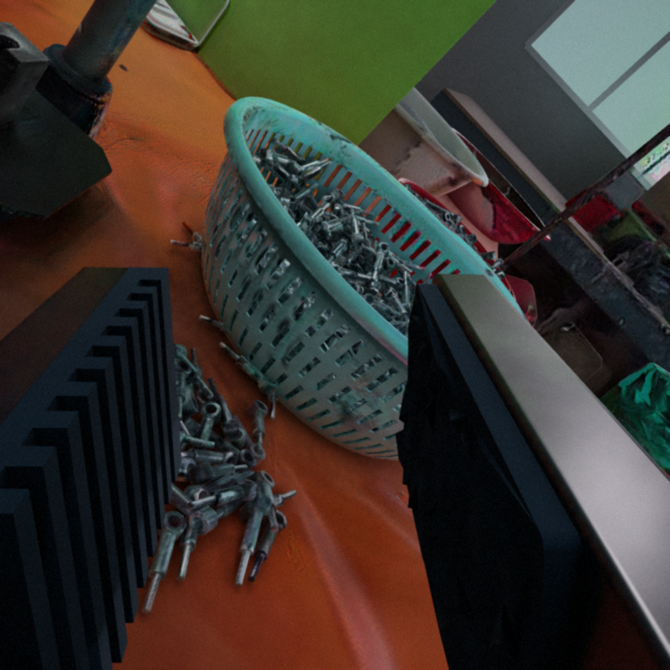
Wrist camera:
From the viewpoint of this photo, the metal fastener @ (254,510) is 29.7 centimetres away.
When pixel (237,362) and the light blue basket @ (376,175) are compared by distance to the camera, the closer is pixel (237,362).
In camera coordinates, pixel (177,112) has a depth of 59.0 centimetres.
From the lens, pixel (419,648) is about 33.3 centimetres away.
